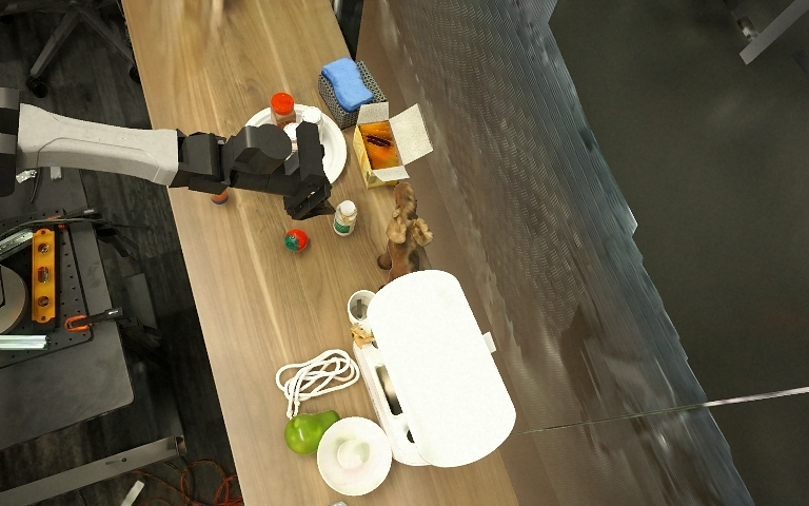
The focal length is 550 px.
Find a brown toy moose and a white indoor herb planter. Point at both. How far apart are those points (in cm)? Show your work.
Brown toy moose: at (403, 233), depth ~ 95.3 cm
White indoor herb planter: at (435, 363), depth ~ 72.1 cm
Offset across the image ~ 18.4 cm
Depth offset = 95.3 - 72.1 = 23.2 cm
Straight-line distance = sqrt(offset across the image**2 + depth offset**2) = sqrt(18.4**2 + 23.2**2) = 29.6 cm
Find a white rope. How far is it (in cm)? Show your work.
Position in the image: (302, 397)
Edges: (284, 394), (349, 357)
Apparent size = sqrt((349 - 284)**2 + (394 - 357)**2) = 75 px
Physical size ~ 13.1 cm
Distance = focal length * physical size / apparent size = 550 * 13.1 / 75 = 96.1 cm
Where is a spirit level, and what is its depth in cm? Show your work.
Position in the image: (40, 319)
Edges: (46, 225), (46, 329)
Apparent size = 329 - 225 = 104 px
Physical size ~ 21.4 cm
Distance = focal length * physical size / apparent size = 550 * 21.4 / 104 = 113.2 cm
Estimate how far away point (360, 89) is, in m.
1.132
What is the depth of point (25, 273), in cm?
110.1
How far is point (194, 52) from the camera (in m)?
1.187
